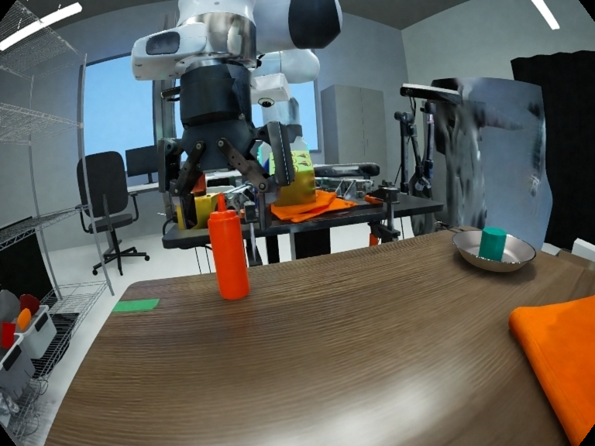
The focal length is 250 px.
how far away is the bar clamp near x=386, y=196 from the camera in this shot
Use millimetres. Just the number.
447
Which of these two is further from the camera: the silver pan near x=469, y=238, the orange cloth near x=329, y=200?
orange cloth
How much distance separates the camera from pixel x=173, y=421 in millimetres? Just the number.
105
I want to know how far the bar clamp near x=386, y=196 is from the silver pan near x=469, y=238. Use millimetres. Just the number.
175
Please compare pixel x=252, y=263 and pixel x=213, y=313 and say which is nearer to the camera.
pixel x=213, y=313
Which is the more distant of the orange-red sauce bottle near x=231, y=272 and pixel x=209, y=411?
orange-red sauce bottle near x=231, y=272
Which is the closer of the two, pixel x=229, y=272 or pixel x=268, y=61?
pixel x=229, y=272
